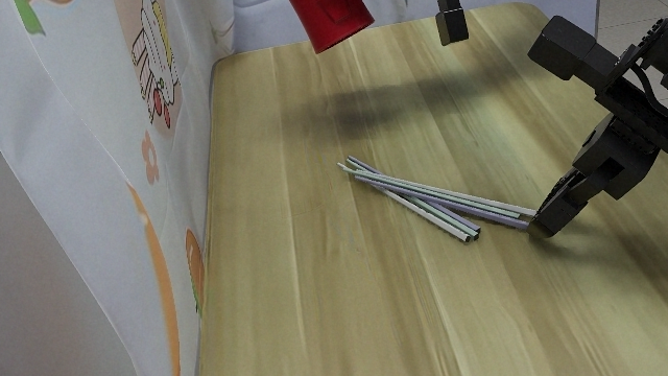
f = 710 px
The green chopstick at (469, 232) is less than 30 centimeters from camera, true? Return JSON. Answer: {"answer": false}
What is the distance between the lavender chopstick at (404, 191) and pixel (436, 117), measured point to point in cm? No need to be exact. Return JSON. Answer: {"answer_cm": 20}
Checking: how far is pixel (359, 224) from the green chopstick at (469, 232) in cm? No need to be exact. Return JSON. Answer: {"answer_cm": 13}
Give the depth of the lavender chopstick at (404, 191) relative to the camera. Report lengths in cm. No need to be exact. Return JSON. Answer: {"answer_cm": 88}
Say the depth of pixel (231, 163). Report lengths in cm. No need to be exact. Return JSON. Answer: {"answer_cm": 102}
Could you estimate how far pixel (367, 281) is from the camera in cm? No need to be exact. Return JSON. Answer: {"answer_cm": 78}
How far into the scene is pixel (483, 281), counting from the camera in cm? No need to be exact. Return JSON. Answer: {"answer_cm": 75}
